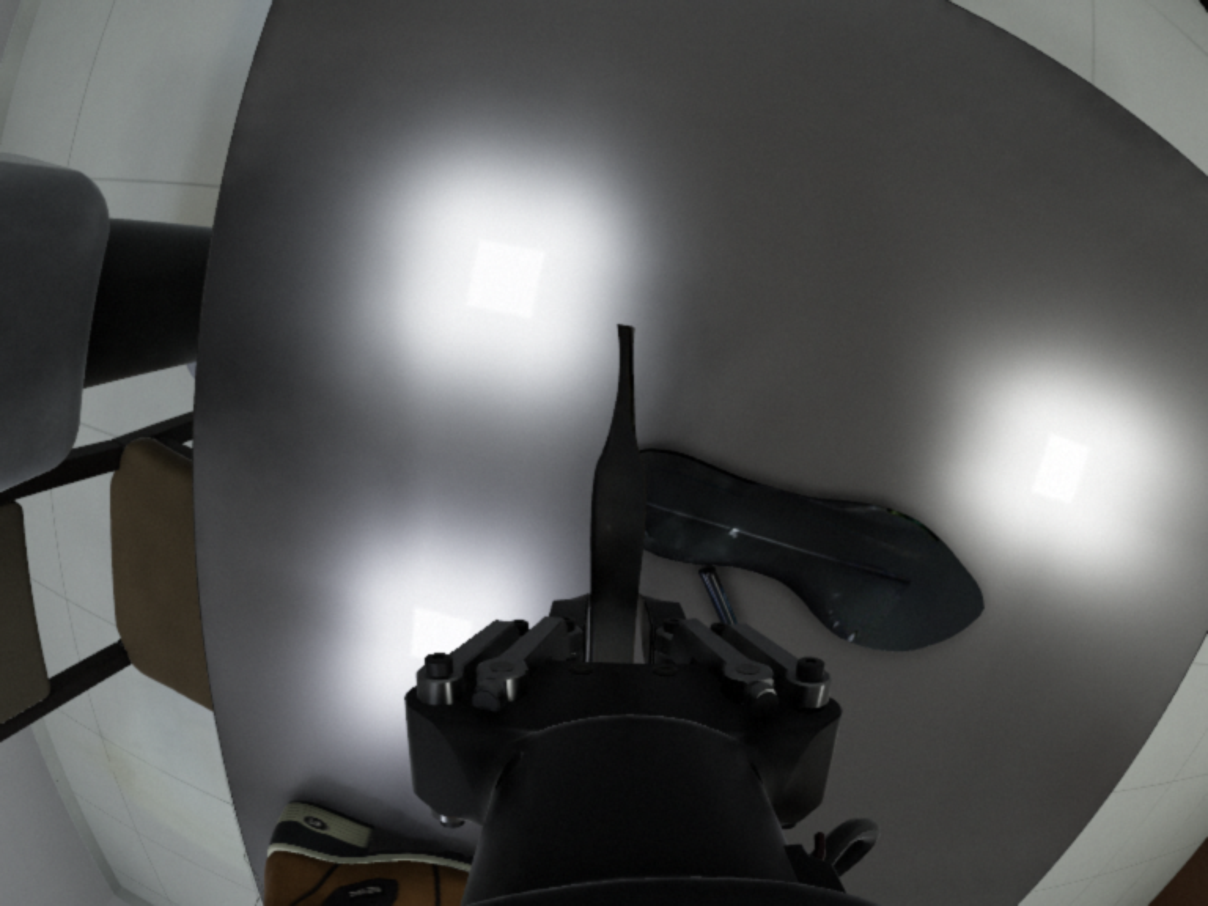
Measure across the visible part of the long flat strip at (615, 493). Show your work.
Real size ≈ 2.0 cm
Edges: (591, 492), (646, 495)
Size in the image = √((646 - 591)² + (495 - 492)²) = 55 px
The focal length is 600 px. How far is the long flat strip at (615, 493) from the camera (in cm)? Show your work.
Distance = focal length × real size / size in the image = 600 × 2.0 / 55 = 21.8 cm
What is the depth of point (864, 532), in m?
0.33
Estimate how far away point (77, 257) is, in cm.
23.1
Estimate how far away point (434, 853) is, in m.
0.40
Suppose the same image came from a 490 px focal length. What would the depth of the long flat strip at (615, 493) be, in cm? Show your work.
Distance = focal length × real size / size in the image = 490 × 2.0 / 55 = 17.8 cm
